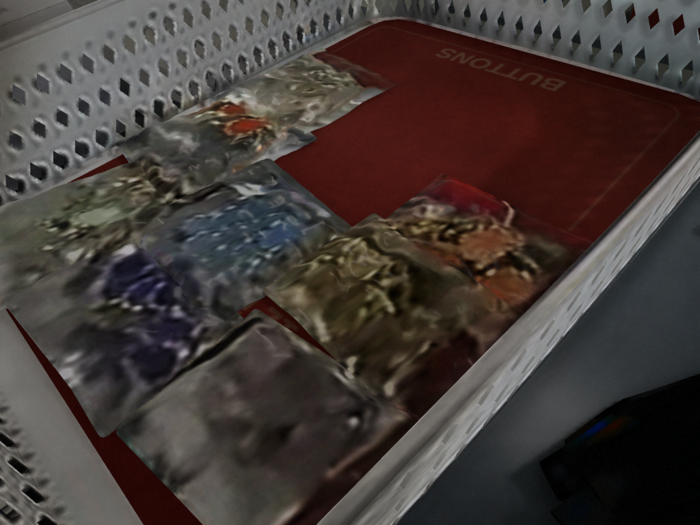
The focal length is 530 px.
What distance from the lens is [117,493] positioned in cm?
15.3

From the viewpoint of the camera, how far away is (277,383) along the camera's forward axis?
165 mm

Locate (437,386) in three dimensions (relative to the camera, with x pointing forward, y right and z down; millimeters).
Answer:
(157, 26, 37)

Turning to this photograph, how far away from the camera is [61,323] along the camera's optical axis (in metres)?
0.194

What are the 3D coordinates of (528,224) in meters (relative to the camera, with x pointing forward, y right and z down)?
(0.203, 0.069, -0.015)

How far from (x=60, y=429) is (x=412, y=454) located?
135 millimetres

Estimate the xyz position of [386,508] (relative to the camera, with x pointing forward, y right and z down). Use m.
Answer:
(0.108, 0.007, 0.051)

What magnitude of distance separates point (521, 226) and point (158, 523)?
15.7cm

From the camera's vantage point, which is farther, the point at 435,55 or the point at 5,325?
the point at 435,55

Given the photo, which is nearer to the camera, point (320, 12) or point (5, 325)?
point (5, 325)

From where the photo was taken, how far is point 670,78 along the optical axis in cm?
26.3

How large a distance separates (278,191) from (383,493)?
0.523 feet

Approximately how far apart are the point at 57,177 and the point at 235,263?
5.25 inches

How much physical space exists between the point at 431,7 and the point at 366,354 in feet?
0.878

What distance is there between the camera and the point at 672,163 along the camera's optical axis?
5.05 inches

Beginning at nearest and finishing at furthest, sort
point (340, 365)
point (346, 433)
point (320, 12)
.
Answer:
point (346, 433) < point (340, 365) < point (320, 12)

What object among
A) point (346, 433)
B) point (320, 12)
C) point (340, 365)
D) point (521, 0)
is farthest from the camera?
point (320, 12)

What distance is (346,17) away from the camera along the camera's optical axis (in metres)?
0.356

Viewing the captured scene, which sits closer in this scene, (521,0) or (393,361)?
(393,361)

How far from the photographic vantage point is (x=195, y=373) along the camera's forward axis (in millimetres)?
171

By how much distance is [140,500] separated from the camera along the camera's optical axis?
149 mm

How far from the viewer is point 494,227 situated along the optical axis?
0.203m

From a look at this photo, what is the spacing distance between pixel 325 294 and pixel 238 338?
3.3cm
